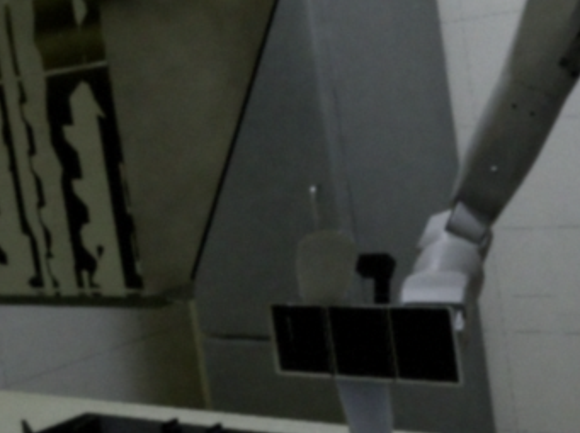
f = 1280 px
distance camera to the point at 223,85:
1.80 meters.
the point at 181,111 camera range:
1.74 meters.
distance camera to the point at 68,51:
2.18 meters.
